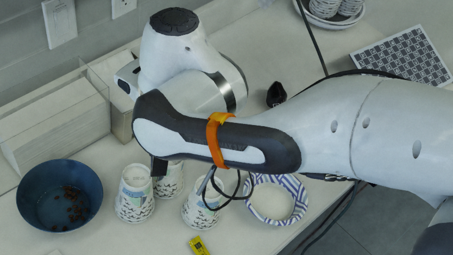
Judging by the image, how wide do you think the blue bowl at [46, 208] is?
Roughly 176mm.
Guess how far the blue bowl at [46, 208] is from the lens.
Approximately 995mm.
